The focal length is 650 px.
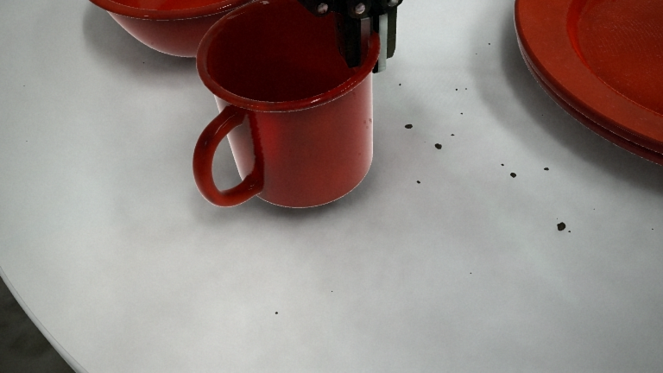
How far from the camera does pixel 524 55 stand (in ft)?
1.36

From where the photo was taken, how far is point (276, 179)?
341mm

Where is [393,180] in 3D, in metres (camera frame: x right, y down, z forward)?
(0.036, -0.004, 0.385)

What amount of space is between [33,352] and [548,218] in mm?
1055

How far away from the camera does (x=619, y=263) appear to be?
1.109 feet

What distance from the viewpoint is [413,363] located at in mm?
309

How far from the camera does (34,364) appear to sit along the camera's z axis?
1134 millimetres

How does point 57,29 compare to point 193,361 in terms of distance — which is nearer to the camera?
point 193,361

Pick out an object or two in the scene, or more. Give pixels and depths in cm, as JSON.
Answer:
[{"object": "red mug", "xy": [303, 91], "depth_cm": 39.7}]

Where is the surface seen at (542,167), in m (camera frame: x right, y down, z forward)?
(0.124, -0.011, 0.384)

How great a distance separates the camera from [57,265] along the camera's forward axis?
0.36 metres

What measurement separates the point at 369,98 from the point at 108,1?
19.7 cm

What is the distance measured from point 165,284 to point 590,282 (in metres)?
0.22

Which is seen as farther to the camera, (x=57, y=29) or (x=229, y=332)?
(x=57, y=29)

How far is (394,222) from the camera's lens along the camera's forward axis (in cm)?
36.4

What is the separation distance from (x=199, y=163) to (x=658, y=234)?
24.2 centimetres

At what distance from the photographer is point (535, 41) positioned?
409 mm

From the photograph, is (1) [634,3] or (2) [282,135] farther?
(1) [634,3]
